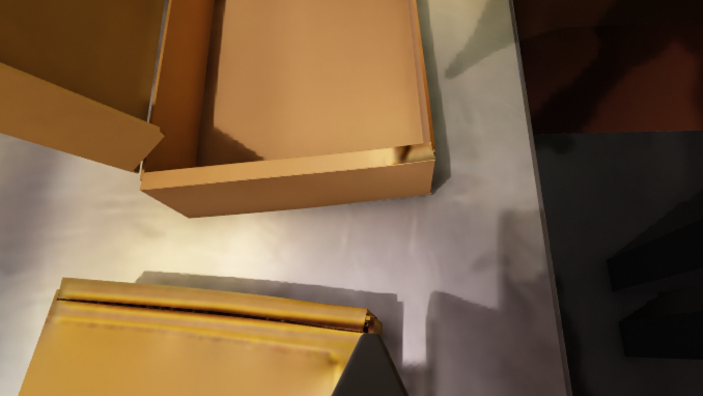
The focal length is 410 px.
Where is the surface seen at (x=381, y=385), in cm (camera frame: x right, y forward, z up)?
(0.5, 7.6, -3.4)

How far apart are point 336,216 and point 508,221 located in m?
0.083

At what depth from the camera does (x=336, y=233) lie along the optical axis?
20.3cm

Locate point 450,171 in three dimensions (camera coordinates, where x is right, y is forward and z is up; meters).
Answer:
(0.050, 0.207, 0.013)

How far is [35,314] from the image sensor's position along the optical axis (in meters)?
0.206

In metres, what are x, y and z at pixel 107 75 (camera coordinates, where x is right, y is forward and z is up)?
(-0.105, 0.182, 0.053)

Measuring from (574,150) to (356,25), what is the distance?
0.621 m

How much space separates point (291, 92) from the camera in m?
0.231

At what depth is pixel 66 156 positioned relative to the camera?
0.236 meters

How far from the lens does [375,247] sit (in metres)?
0.199

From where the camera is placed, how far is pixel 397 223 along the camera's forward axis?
7.92 inches

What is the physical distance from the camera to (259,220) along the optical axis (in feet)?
0.689

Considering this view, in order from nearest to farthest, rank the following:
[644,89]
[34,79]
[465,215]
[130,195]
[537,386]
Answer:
1. [34,79]
2. [537,386]
3. [465,215]
4. [130,195]
5. [644,89]

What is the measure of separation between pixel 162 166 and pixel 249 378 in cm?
10.4

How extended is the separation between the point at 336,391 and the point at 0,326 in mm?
213

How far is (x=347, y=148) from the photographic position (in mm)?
215

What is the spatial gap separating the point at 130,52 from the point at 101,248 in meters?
0.098

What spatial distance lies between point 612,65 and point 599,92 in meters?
0.092

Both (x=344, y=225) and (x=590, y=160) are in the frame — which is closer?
(x=344, y=225)

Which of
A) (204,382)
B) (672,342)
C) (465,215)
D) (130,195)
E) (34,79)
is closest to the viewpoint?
(34,79)

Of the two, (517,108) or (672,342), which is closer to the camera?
(517,108)

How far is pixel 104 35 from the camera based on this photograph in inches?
7.28

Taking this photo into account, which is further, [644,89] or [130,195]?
[644,89]
